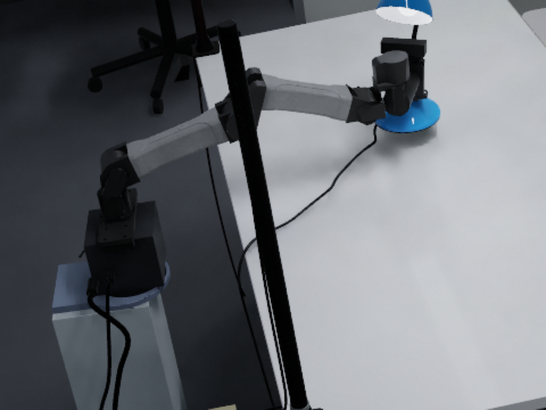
Check: the surface at (204,27) nearer than 6 m to camera? (yes/no) yes
Check: the surface at (305,101) nearer than 6 m to camera? (yes/no) yes
Check: the surface at (332,96) nearer than 6 m to camera? (yes/no) yes
Check: the surface at (526,55) nearer than 4 m to camera? (yes/no) yes
Check: the surface at (520,325) nearer than 4 m to camera? (yes/no) yes
Check: the surface at (226,202) nearer than 2.3 m to camera? (yes/no) no
Guess how far the surface at (479,271) is from the lens. I need it in m. Reply in plain English. The surface at (479,271) is at a depth of 2.43 m.
I'd like to know the distance between the surface at (332,96) and the surface at (526,55). I need it in m. Reply in plain English. The 3D distance between the surface at (332,96) and the surface at (526,55) comes to 0.68 m.
